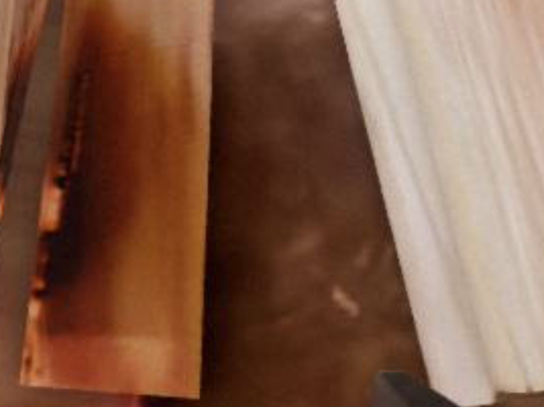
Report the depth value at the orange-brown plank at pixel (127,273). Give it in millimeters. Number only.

254

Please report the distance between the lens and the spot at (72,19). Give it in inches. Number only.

11.0

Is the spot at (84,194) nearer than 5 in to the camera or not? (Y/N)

N.

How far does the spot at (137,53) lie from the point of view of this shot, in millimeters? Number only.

281

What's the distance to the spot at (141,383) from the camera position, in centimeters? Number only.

24.4

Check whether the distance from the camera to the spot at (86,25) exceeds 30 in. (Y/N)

N.

